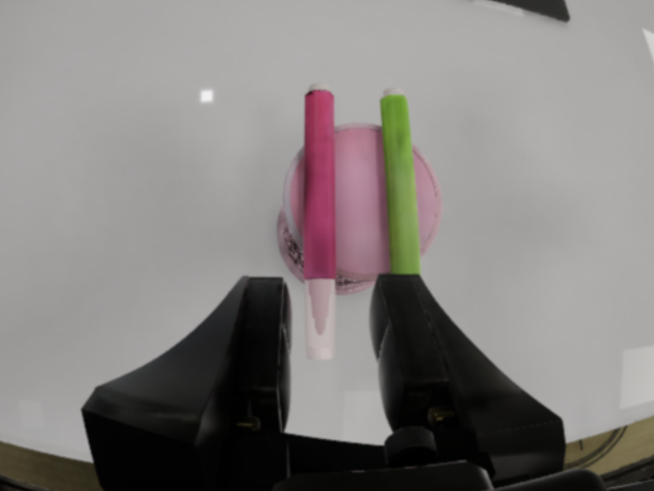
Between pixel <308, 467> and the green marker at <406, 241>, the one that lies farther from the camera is the green marker at <406, 241>.
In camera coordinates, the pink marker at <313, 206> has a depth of 0.181 meters.
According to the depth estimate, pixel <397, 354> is 0.090 meters from the camera.
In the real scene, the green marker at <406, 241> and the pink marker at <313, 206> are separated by 0.044 meters, point to point.
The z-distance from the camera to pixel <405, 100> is 0.195 meters.
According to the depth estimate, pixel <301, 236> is 0.193 meters from the camera.
